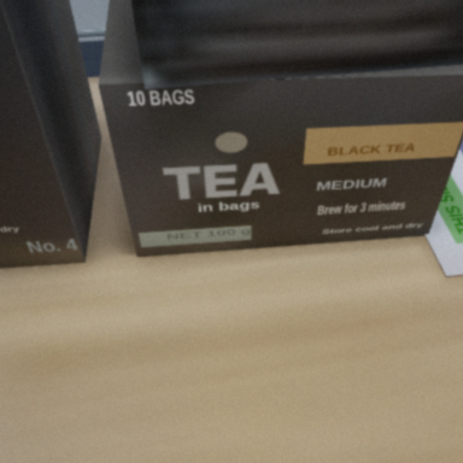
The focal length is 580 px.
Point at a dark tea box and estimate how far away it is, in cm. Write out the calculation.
Location: (330, 148)
Opposite edges: (107, 123), (447, 183)
Size in the image = √((447 − 107)² + (183 − 123)²) = 345 px
Physical size ≈ 14.8 cm
Depth = focal length × physical size / size in the image = 580 × 14.8 / 345 = 24.9 cm
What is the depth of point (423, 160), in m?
0.252
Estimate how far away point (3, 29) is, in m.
0.179
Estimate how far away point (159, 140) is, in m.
0.221
